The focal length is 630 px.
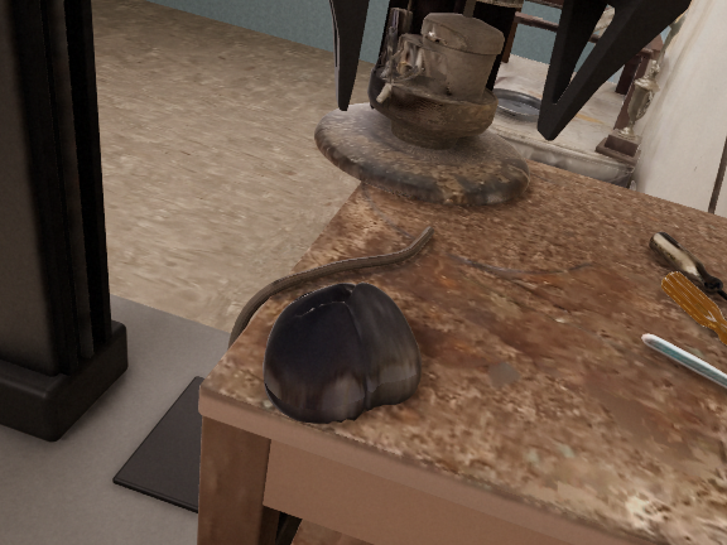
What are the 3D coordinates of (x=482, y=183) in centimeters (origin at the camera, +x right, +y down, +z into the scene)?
(10.1, -7.5, 52.4)

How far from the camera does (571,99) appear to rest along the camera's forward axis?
0.837 feet

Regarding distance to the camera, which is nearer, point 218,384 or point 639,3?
point 639,3

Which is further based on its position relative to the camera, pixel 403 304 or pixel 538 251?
pixel 538 251

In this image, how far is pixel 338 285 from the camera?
1.107ft

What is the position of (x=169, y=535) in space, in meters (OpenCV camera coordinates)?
(-0.220, 0.300, 0.730)

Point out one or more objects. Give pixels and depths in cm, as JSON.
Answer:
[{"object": "trophy", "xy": [610, 146], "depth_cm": 121.1}, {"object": "dark cable", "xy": [274, 290], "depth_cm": 37.1}]

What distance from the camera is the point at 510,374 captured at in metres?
0.349

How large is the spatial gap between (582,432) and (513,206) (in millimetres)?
256

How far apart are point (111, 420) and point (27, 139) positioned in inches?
15.65

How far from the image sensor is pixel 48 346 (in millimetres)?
759

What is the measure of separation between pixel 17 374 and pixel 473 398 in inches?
25.91

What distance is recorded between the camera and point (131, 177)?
1.821 meters

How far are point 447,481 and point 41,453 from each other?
679 mm

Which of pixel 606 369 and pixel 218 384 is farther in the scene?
pixel 606 369

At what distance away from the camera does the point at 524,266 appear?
45.1 centimetres

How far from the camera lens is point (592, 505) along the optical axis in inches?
11.10

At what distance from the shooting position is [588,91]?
0.250m
